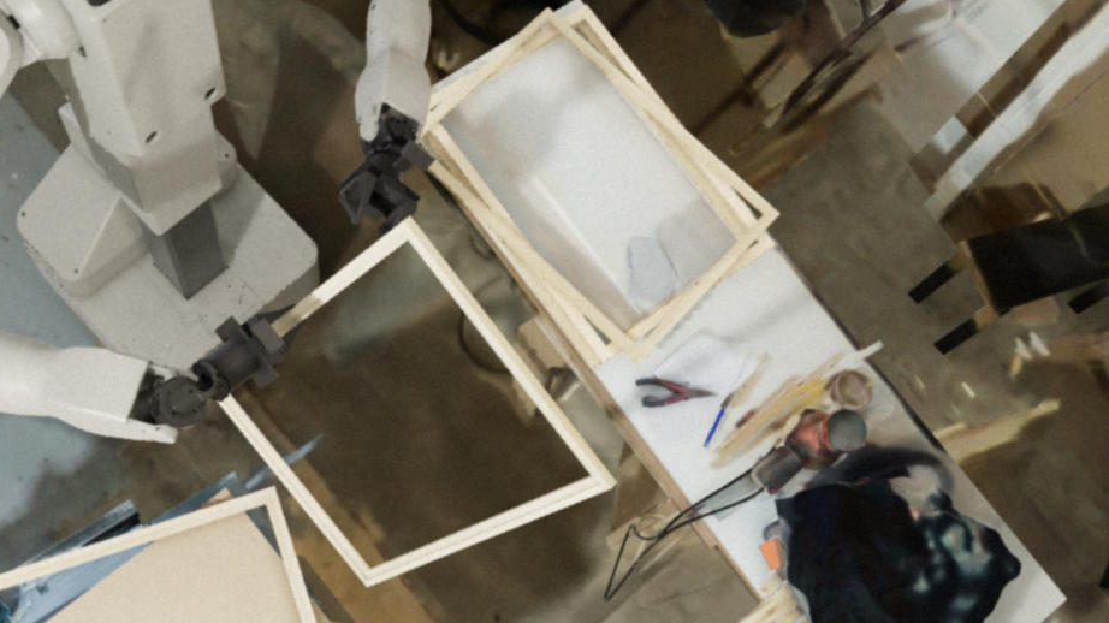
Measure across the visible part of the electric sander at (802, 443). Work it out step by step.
Physical span ≈ 21.4 cm
Opposite edges: (751, 469), (859, 415)
Span in pixels = sqrt((859 - 751)^2 + (469 - 415)^2) = 121 px
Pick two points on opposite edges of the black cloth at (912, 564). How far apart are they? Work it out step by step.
Physical span ≈ 40.9 cm
Opposite edges: (786, 570), (1019, 560)
Span in pixels = sqrt((1019 - 786)^2 + (570 - 560)^2) = 233 px
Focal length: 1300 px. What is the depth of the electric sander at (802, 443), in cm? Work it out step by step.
Depth = focal length * physical span / span in pixels = 1300 * 21.4 / 121 = 229.9 cm
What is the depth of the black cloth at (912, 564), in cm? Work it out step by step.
Depth = focal length * physical span / span in pixels = 1300 * 40.9 / 233 = 228.2 cm
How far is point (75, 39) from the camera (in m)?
1.813
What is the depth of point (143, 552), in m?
2.119
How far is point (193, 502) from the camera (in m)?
2.252
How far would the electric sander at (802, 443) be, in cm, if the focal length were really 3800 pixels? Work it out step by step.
Depth = focal length * physical span / span in pixels = 3800 * 21.4 / 121 = 672.1 cm
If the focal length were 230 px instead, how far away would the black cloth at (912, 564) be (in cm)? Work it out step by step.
Depth = focal length * physical span / span in pixels = 230 * 40.9 / 233 = 40.4 cm
